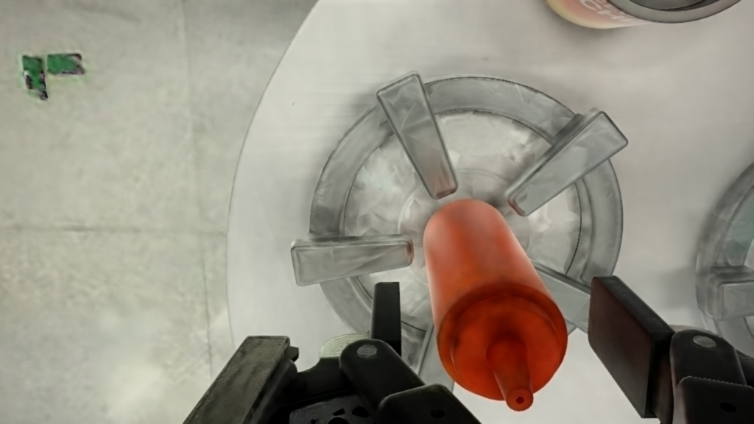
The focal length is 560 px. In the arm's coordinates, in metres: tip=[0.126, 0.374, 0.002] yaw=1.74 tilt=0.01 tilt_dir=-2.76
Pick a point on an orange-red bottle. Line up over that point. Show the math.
Orange-red bottle: at (485, 248)
Spot straight below the gripper: (461, 233)
Gap right in the image ≈ 0.000 m
Gap up in the image ≈ 0.014 m (as if seen from straight overhead; perspective puts the point's pixel below the landing spot)
Image right, in the arm's axes = (cos(yaw), sin(yaw)) = (cos(1.74), sin(1.74)) = (-0.168, 0.986)
Image up, in the arm's axes = (-sin(yaw), cos(yaw)) = (-0.986, -0.168)
Move = gap right · image right + gap up · image up = 0.000 · (-0.168, 0.986) + 0.014 · (-0.986, -0.168) = (-0.014, -0.002) m
New position = tip + move = (0.126, 0.374) + (-0.014, -0.002) = (0.112, 0.372) m
Distance to move = √((-0.014)² + (-0.002)²) = 0.014 m
Lined up already (within 0.02 m)? 0.014 < 0.02, so yes
